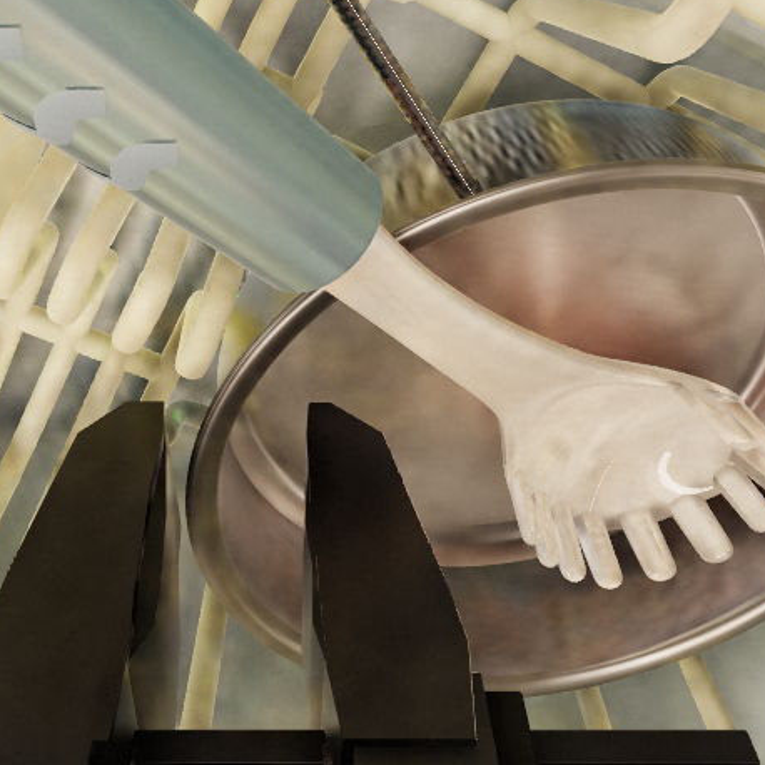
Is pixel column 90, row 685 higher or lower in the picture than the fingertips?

lower

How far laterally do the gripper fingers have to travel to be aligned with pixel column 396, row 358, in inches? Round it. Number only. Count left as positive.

-1

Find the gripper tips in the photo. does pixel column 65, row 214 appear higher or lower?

higher

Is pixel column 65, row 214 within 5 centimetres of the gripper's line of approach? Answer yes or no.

yes

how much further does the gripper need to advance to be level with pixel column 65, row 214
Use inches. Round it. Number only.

2

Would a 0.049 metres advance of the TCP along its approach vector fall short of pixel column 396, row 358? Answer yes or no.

no

